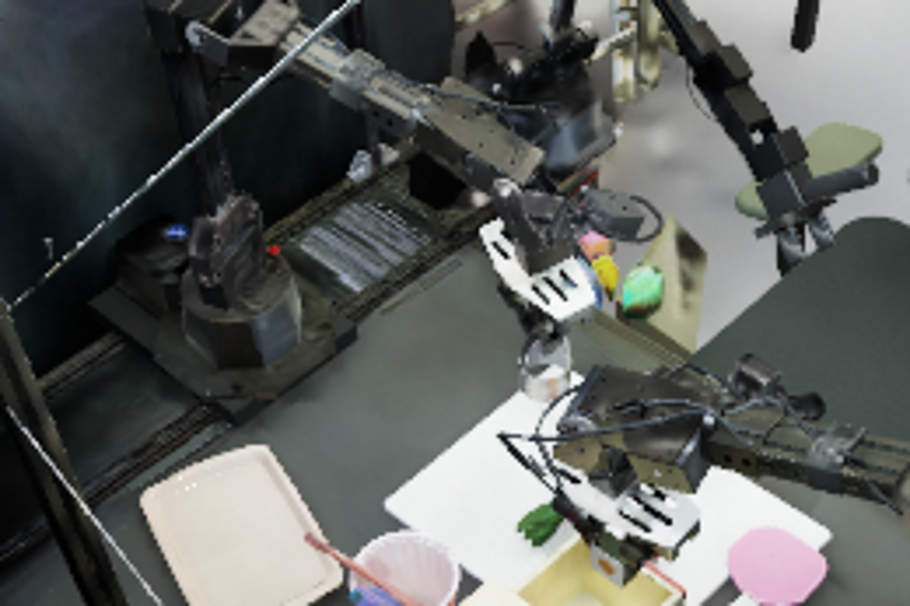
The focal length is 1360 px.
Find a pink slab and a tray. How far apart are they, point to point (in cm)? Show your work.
Pink slab: at (785, 579), depth ≈ 131.6 cm
Tray: at (232, 509), depth ≈ 143.4 cm
Difference across the image ≈ 55.4 cm
Depth difference = 143.4 − 131.6 = 11.8 cm
Straight-line distance = √(difference across the image² + depth difference²) = √(55.4² + 11.8²) = 56.6 cm
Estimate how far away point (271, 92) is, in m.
1.604
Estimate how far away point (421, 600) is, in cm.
132.0
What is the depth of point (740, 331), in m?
1.785
